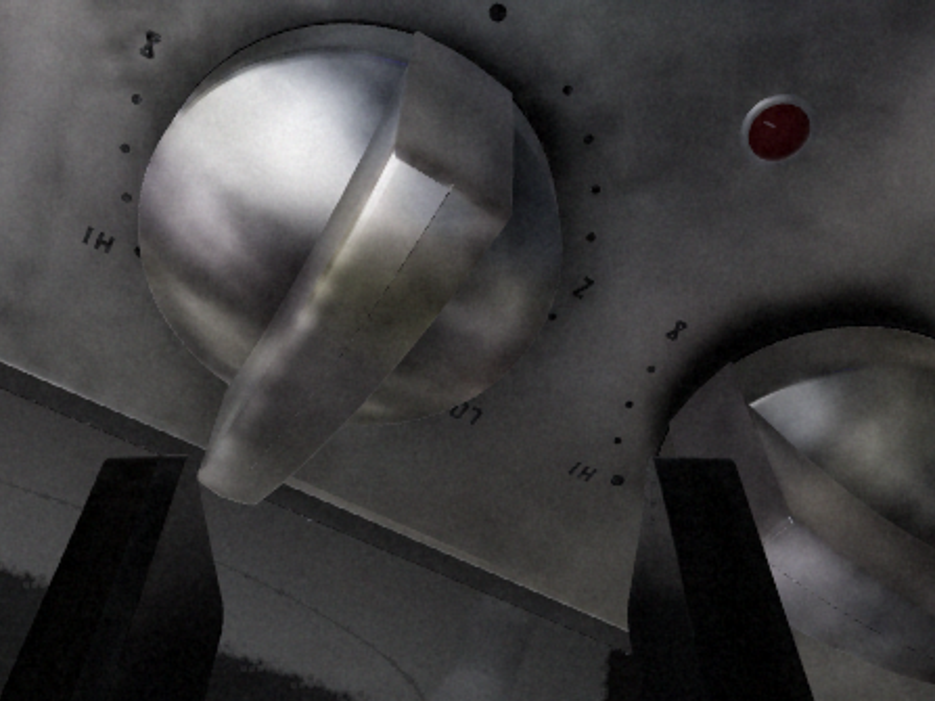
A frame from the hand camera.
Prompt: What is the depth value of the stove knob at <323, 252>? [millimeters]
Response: approx. 105 mm

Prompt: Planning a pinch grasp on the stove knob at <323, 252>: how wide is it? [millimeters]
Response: approx. 51 mm

